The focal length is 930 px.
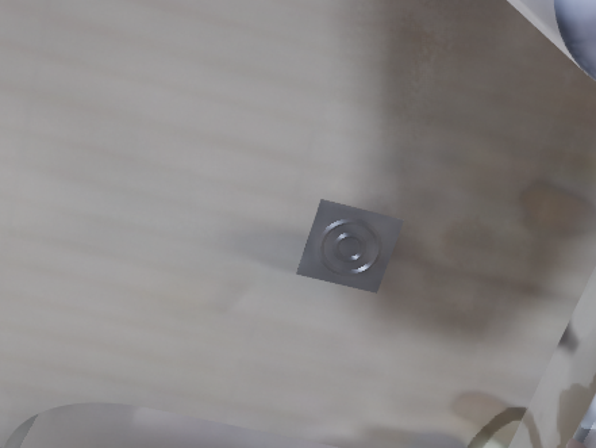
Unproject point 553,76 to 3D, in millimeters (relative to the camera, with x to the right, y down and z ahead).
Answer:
(276, -159, 1000)

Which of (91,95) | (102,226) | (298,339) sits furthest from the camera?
(298,339)

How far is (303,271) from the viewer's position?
1.091 meters

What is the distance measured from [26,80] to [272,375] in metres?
0.459

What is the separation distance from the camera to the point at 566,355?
44.18 inches

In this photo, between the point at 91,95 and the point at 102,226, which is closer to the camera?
the point at 91,95

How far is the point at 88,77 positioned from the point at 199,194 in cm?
17.5

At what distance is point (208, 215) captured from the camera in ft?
3.468

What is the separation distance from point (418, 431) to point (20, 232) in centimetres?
55.6

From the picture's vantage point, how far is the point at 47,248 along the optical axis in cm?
106.7

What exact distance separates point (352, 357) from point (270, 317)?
0.117 meters

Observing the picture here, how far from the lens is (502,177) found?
3.445 ft

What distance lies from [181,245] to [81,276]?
124 millimetres

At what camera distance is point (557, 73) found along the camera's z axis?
0.999 meters

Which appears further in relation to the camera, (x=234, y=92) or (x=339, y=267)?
(x=339, y=267)

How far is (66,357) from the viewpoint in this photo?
113.3cm

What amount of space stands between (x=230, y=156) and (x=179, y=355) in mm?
269

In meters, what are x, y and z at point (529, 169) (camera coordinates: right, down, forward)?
(0.261, -0.061, 1.047)

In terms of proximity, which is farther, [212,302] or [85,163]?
[212,302]

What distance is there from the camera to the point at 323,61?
38.70 inches

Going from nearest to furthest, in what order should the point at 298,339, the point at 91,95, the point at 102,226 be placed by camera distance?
the point at 91,95
the point at 102,226
the point at 298,339

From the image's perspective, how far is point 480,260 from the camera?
109.6 cm

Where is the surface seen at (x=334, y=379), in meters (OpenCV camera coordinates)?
(0.046, 0.194, 1.162)
